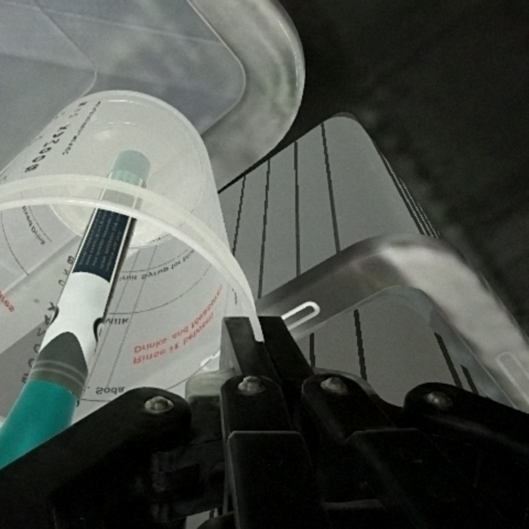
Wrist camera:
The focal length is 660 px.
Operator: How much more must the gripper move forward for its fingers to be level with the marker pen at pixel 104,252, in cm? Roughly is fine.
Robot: 5 cm forward.
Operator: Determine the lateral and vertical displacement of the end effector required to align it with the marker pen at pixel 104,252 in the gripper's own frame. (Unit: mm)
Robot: The gripper should go 39 mm to the left and 14 mm up.
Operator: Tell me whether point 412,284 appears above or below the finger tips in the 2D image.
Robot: In the 2D image, point 412,284 is above the finger tips.
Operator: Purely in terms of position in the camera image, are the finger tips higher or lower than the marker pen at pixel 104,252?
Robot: In the camera image, the finger tips appear lower than the marker pen at pixel 104,252.
